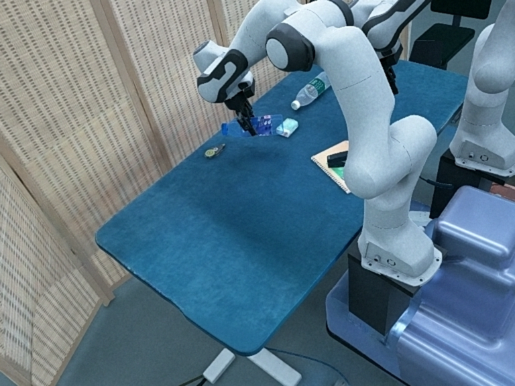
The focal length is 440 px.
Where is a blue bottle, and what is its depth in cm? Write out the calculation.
Position in the image: (273, 122)
Edges: (266, 116), (268, 135)
Size in the image = √((268 − 266)² + (135 − 116)²) = 19 px
Real size ≈ 6.5 cm
Depth = focal length × real size ÷ size in the image = 440 × 6.5 ÷ 19 = 150.5 cm
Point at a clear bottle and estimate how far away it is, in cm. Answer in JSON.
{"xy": [304, 98], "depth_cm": 173.1}
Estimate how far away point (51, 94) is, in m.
1.49
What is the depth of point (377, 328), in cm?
141.1
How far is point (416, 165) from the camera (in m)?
0.98
